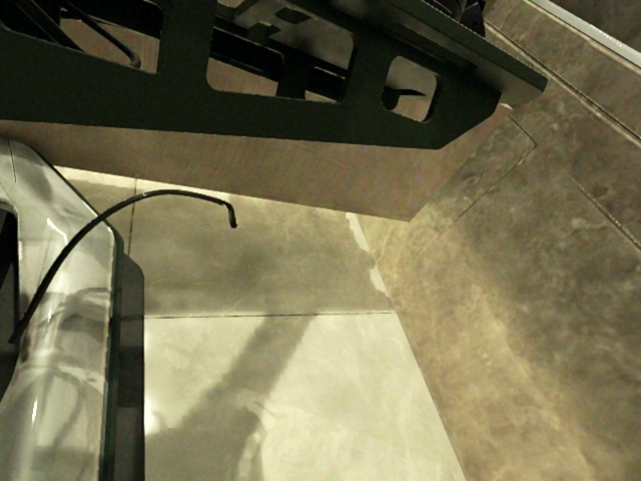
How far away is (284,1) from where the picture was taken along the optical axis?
0.120 metres

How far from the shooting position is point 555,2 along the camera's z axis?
100.2cm

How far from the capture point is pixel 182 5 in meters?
0.107

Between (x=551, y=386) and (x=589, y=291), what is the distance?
0.522ft

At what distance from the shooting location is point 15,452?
219 mm

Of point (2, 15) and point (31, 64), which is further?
point (2, 15)

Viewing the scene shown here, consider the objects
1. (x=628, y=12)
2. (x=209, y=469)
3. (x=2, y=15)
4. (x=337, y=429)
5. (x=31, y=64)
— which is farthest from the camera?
(x=628, y=12)

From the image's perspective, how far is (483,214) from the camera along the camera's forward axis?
650 mm

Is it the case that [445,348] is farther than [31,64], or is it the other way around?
[445,348]

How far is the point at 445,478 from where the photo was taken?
61.7 centimetres

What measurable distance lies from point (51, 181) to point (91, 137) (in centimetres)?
7.3

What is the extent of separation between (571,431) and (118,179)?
0.924 meters

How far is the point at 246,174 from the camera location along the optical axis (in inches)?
19.81

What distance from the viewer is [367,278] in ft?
2.849

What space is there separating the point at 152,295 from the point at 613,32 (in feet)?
5.258

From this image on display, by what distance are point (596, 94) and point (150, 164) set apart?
65.2 centimetres

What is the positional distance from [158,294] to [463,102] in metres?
0.583

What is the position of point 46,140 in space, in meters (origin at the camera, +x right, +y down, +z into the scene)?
(-0.317, -0.115, 0.391)

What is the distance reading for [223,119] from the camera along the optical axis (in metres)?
0.124

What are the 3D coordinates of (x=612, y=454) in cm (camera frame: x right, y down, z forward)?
(39.1, 28.7, 45.2)

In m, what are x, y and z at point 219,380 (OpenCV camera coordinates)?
(-0.165, 0.229, 0.553)

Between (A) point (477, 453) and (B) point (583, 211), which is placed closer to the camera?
(B) point (583, 211)

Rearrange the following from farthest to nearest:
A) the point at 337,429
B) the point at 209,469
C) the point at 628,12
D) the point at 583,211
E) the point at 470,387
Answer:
the point at 628,12 > the point at 470,387 > the point at 337,429 > the point at 583,211 > the point at 209,469
